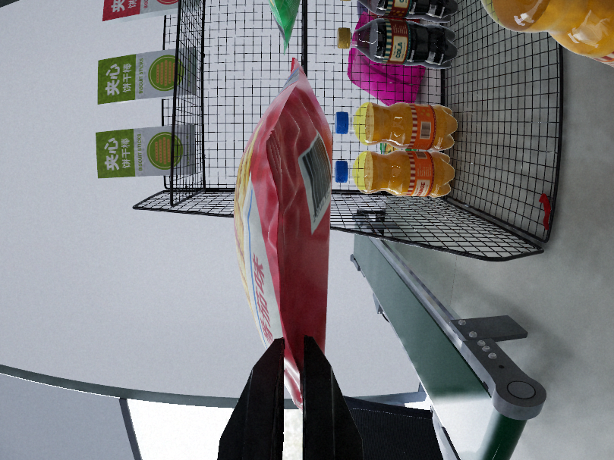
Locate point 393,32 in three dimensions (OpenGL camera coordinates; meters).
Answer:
(0.106, 0.243, -0.397)

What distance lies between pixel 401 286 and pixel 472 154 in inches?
7.72

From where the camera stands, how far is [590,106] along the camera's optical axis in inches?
7.98

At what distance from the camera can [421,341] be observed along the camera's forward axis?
390mm

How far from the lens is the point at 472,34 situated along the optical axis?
36.8 centimetres

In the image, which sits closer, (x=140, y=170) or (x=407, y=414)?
(x=140, y=170)

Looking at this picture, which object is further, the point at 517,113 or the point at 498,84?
the point at 498,84

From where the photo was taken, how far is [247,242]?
0.447 feet

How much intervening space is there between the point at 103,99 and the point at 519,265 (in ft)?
1.751

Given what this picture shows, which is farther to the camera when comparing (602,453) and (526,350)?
(526,350)

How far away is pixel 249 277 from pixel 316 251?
0.118ft

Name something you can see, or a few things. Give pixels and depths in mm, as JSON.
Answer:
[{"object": "green conveyor", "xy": [473, 403], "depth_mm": 253}, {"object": "black wire rack", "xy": [495, 259], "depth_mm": 243}, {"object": "green box", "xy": [130, 74], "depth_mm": 413}, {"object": "orange drink bottle", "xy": [609, 24], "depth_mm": 105}, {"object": "red chip bag", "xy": [291, 154], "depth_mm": 100}]

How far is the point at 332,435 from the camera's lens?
0.081 meters

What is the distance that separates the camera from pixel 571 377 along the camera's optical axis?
0.221 m

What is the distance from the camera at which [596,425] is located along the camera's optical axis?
7.08 inches

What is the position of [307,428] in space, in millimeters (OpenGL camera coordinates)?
(0, -49, -82)

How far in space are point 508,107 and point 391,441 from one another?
89.2 cm

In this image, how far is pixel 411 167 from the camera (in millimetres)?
446
